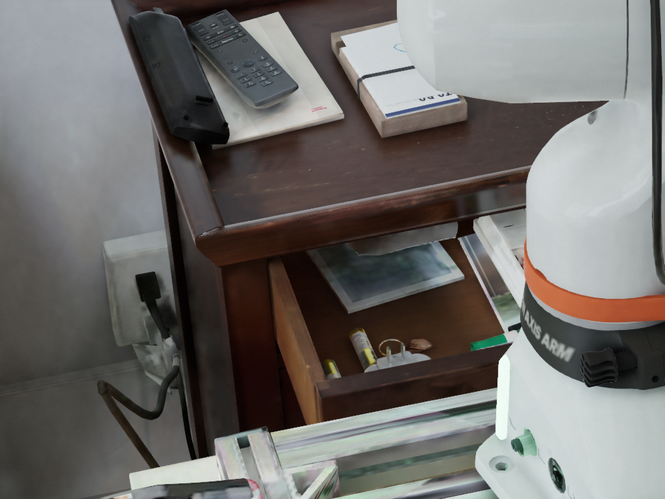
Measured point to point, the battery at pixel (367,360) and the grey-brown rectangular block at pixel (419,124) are 0.2 m apart.
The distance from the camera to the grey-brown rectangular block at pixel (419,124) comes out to 1.9 m.
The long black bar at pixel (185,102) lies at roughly 1.9 m from the camera.
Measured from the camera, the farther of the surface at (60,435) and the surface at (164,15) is the surface at (60,435).
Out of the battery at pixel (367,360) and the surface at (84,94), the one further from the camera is the surface at (84,94).
